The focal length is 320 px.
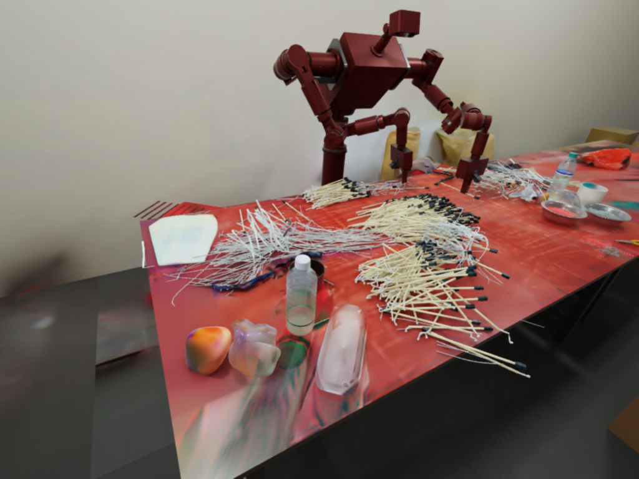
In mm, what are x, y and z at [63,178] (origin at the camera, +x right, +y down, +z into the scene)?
(-1239, -295, 1528)

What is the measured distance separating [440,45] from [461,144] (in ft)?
2.941

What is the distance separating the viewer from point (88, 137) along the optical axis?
1.496 meters

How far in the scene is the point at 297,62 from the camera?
1.220 m

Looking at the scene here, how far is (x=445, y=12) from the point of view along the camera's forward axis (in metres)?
2.095

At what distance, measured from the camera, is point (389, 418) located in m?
1.226

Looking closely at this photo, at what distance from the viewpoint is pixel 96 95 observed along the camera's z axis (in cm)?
143.5

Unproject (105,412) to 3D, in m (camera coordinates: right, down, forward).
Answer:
(-0.804, 0.649, 1.182)

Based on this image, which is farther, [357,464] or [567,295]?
[357,464]

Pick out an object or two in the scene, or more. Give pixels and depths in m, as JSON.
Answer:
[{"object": "translucent tray", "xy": [345, 350], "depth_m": 0.694}, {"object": "clear plastic bottle", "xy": [560, 182], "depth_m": 1.442}, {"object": "white sheet", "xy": [167, 243], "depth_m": 0.998}]

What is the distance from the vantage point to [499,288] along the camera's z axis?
3.012 ft

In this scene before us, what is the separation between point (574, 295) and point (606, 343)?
388mm

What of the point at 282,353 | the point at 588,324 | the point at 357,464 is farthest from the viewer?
the point at 588,324

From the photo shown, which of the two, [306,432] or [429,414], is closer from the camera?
[306,432]

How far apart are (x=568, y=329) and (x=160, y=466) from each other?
1849mm

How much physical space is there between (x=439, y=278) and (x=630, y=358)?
149.1 centimetres

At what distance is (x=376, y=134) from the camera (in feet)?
7.567

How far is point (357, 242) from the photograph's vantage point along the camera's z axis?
1088 mm
